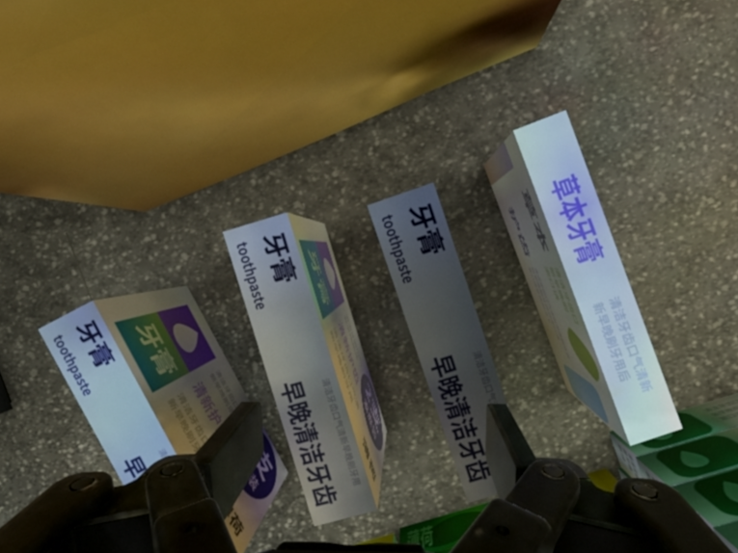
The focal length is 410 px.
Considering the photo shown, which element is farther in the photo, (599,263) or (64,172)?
(64,172)

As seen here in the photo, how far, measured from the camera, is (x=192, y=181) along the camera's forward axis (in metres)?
0.41

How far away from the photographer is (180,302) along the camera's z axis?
419 millimetres

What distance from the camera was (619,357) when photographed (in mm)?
288

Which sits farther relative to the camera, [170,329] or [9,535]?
[170,329]

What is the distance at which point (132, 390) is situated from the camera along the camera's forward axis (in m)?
0.32

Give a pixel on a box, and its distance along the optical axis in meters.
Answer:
(463, 388), 0.290 meters

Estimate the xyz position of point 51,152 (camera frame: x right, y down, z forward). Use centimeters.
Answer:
(-21.7, -8.5, 29.2)

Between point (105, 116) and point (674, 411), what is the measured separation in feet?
1.44

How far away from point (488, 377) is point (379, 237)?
0.13 metres

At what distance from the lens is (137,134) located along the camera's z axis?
0.30m

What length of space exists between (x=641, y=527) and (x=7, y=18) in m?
0.28

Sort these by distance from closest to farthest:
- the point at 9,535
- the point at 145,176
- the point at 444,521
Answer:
the point at 9,535 < the point at 145,176 < the point at 444,521

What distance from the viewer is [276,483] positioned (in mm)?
416

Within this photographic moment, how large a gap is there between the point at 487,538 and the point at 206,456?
7.8cm

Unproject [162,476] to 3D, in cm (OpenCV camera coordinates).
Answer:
(-5.0, 4.9, 10.3)

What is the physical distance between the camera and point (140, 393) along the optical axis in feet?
1.04

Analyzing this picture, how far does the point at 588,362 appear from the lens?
31.3 centimetres
